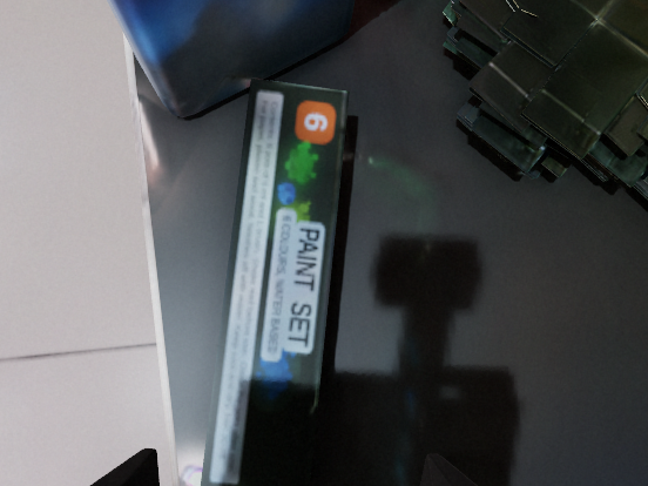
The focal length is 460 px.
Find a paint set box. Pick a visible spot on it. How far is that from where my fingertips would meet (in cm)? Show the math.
Where the fingertips would meet: pixel (290, 471), depth ≈ 11.0 cm
Paint set box: pixel (261, 459), depth ≈ 18.1 cm
Ahead = object depth − fingertip depth = 18.1 − 11.0 = 7.1 cm
Right of the fingertips ≈ -1.4 cm
Down from the fingertips ≈ 2.2 cm
Total distance = √(ahead² + right² + down²) = √(7.1² + (-1.4)² + 2.2²) = 7.6 cm
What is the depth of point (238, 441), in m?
0.181
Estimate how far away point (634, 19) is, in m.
0.205
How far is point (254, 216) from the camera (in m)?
0.190
